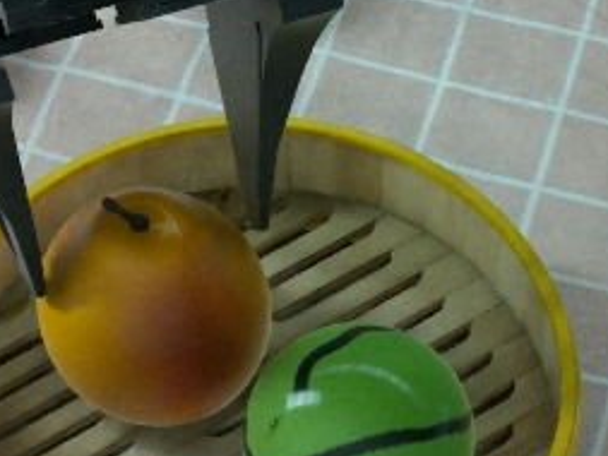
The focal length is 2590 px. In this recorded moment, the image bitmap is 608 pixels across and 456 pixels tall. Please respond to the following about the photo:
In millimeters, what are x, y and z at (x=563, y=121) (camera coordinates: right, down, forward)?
(101, -41, 1005)

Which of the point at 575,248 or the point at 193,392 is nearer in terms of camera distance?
the point at 193,392

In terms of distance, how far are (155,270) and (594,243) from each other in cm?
21.4

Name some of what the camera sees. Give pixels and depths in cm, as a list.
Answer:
- orange toy pear [152, 318]: 83.4 cm
- green toy watermelon [404, 435]: 81.0 cm

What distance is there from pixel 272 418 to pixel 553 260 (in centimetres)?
18.4

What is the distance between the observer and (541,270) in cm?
88.3

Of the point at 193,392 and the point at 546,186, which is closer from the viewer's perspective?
the point at 193,392

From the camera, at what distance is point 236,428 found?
3.021 feet

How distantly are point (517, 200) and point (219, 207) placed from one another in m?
0.118

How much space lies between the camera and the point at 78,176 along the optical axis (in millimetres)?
912

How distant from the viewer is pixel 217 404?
87.0 cm

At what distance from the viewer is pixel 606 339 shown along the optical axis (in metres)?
0.946

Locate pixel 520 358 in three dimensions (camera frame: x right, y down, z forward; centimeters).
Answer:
(7.6, 4.6, 90.8)

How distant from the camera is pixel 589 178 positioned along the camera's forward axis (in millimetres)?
989

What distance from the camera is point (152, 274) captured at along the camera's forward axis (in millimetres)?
826

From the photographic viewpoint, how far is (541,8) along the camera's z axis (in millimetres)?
1039

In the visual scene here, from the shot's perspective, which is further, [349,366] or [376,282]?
[376,282]
